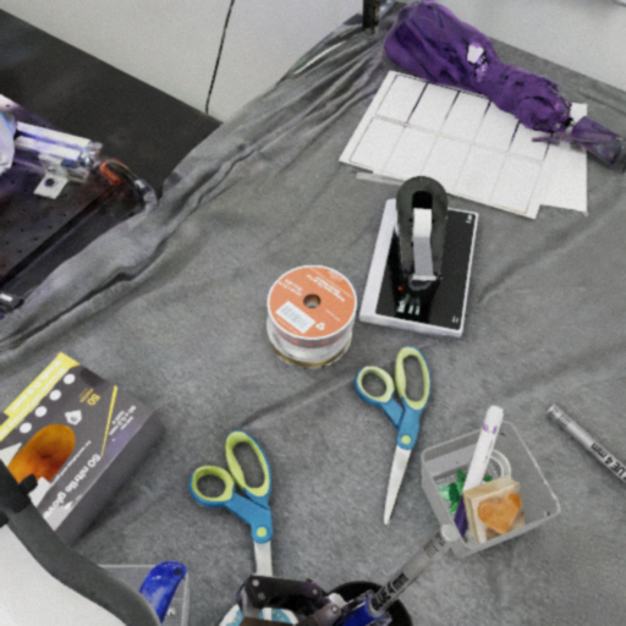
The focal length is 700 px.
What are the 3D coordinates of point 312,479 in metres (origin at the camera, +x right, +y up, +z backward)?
(-0.001, -0.175, -0.732)

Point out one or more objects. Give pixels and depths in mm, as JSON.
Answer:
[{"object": "white label sheets", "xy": [407, 114], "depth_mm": 1042}, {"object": "purple umbrella", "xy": [450, 60], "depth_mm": 1039}, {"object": "blue capped marker", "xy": [380, 600], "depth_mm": 527}, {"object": "black tape dispenser", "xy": [421, 262], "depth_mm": 796}]

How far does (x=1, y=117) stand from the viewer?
35.13 inches

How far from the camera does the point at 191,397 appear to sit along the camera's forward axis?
78.6cm

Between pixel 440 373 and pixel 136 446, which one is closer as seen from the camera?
pixel 136 446

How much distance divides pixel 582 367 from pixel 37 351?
632mm

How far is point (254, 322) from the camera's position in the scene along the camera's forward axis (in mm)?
843

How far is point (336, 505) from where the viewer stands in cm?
71.7

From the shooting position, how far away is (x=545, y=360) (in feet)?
2.669

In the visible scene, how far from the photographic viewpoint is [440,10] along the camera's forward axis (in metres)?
1.057

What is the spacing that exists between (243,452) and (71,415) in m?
0.181

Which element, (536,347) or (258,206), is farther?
(258,206)

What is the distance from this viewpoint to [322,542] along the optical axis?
27.42 inches

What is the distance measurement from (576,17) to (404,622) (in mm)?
899

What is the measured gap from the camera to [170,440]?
2.483 feet

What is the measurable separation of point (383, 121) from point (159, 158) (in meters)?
0.330

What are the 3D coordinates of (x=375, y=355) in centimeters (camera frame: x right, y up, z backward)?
(7.3, -4.9, -81.4)
